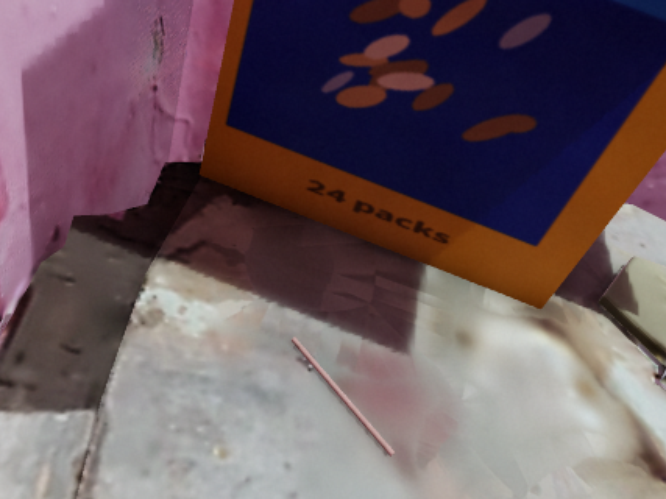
Farther one, the spot at pixel x=563, y=17 or the spot at pixel x=576, y=244?
A) the spot at pixel x=563, y=17 B) the spot at pixel x=576, y=244
B
What's the length of the vector from the spot at pixel x=587, y=159 to the spot at pixel x=576, y=244?
A) 52 mm B) 192 mm C) 100 mm
A
What depth would a depth sensor at the camera report for the spot at pixel x=587, y=159?
A) 174 mm B) 321 mm
B
What depth does the camera see the spot at pixel x=390, y=25 at?
A) 1336 mm B) 143 mm C) 301 mm D) 635 mm
C
Looking at this photo, what's the depth of the spot at pixel x=231, y=55?
A) 328 mm B) 232 mm
A
